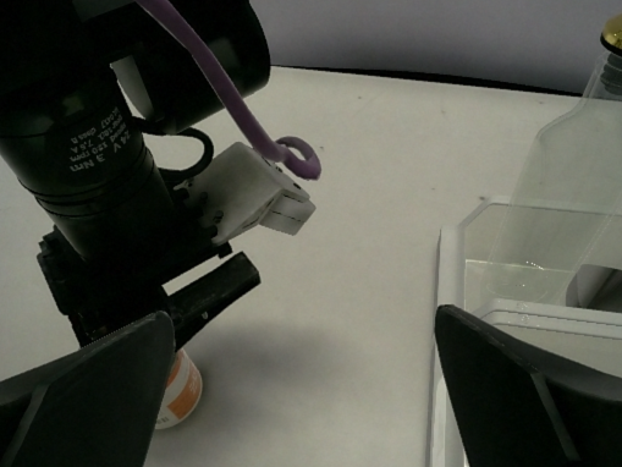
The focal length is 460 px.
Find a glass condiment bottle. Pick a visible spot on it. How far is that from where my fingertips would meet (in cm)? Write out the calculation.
Where the fingertips would meet: at (305, 299), depth ≈ 14.2 cm
Glass condiment bottle: at (590, 139), depth ≈ 26.4 cm
Ahead = object depth − fingertip depth = 26.4 − 14.2 = 12.2 cm
Right of the fingertips ≈ 15.5 cm
Down from the fingertips ≈ -7.7 cm
Distance = √(ahead² + right² + down²) = √(12.2² + 15.5² + (-7.7)²) = 21.2 cm
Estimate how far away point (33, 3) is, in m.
0.14
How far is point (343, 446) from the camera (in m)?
0.37
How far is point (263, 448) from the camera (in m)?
0.37
